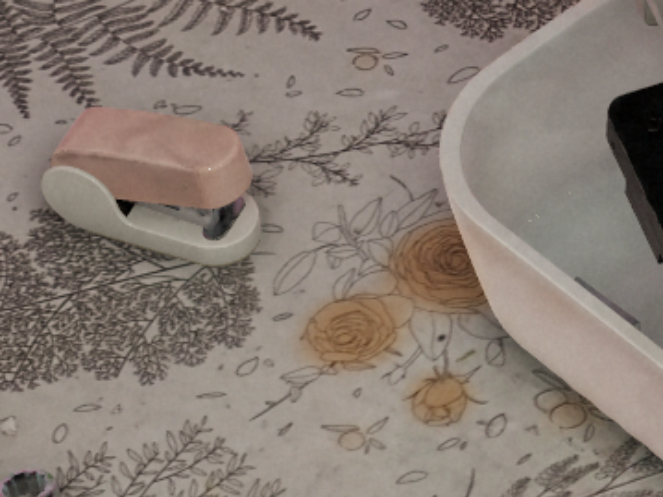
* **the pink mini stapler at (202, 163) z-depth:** 1.45 m
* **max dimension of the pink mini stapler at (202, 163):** 0.06 m
